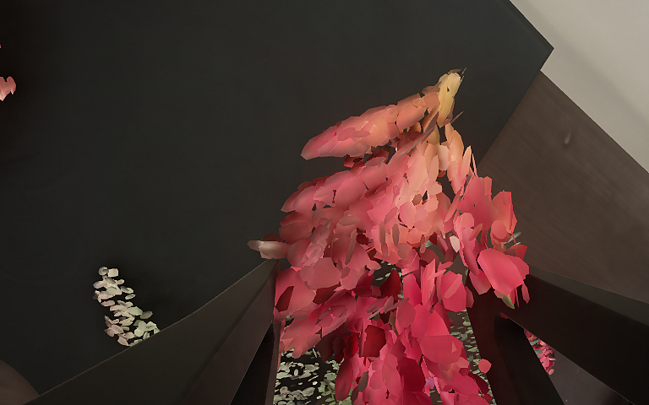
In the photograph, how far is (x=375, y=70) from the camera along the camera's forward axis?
0.678 ft

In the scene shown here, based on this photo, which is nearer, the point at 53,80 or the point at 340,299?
the point at 340,299

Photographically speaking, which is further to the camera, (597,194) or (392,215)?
(597,194)

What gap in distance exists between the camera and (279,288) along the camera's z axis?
2.86 inches

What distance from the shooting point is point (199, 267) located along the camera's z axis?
0.678 feet

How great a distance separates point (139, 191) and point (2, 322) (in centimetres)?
10.2

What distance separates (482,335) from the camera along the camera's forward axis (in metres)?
0.07

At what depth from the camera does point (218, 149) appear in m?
0.20

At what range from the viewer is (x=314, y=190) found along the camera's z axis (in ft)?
0.27

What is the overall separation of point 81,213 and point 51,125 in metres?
0.05

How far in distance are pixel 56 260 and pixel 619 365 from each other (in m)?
0.23

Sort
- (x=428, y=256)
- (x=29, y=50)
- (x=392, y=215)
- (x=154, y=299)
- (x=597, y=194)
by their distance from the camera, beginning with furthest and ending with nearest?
(x=597, y=194) > (x=154, y=299) > (x=29, y=50) > (x=428, y=256) > (x=392, y=215)

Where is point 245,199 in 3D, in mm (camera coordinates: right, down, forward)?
(-46, -2, 205)

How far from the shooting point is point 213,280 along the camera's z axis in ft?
0.69

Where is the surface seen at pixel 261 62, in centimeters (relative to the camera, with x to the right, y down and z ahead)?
(-3.5, -7.7, 19.1)

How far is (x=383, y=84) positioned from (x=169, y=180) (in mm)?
136

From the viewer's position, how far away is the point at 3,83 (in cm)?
15.7
